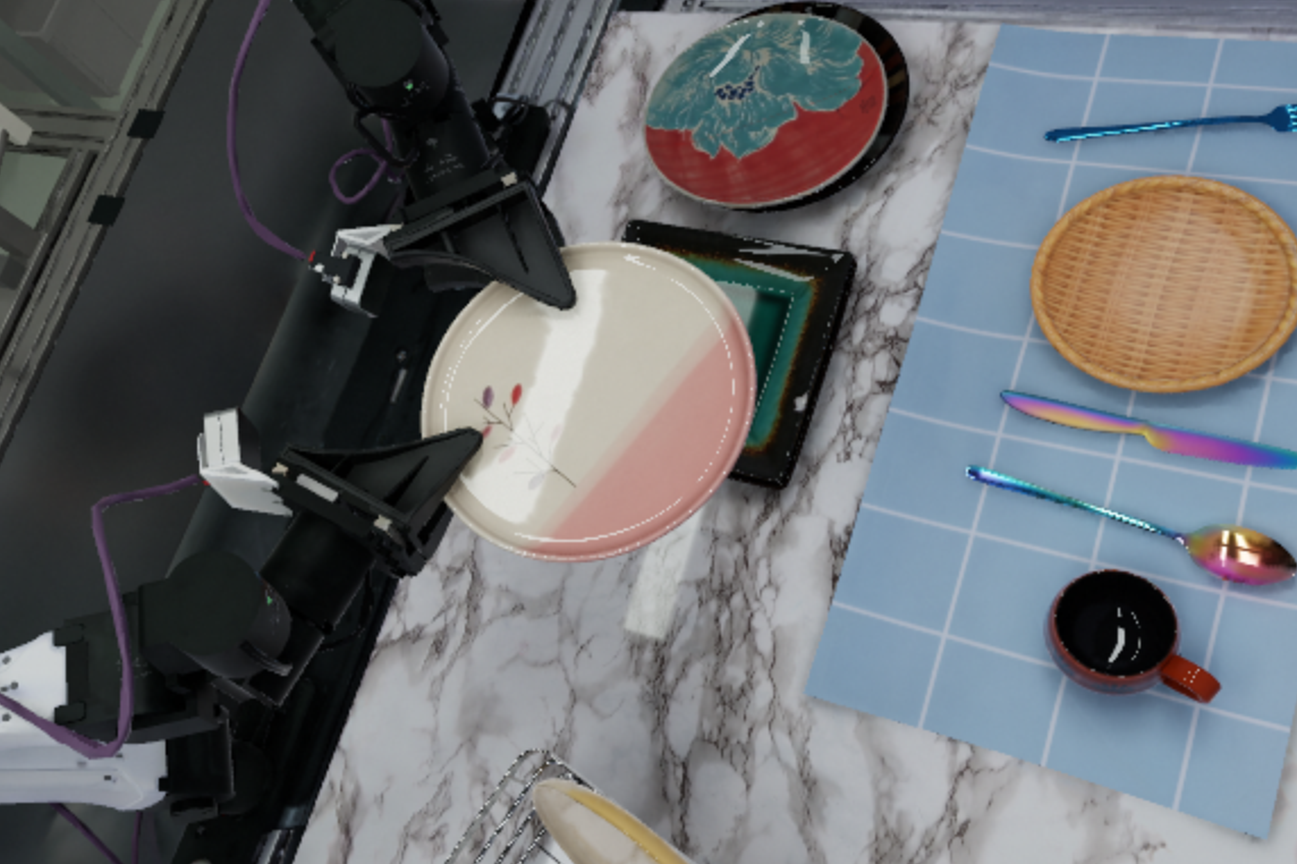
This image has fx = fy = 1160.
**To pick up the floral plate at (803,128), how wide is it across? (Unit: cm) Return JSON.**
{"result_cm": 21.7}

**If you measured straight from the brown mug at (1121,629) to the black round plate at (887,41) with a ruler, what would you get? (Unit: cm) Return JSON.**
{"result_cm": 54.1}

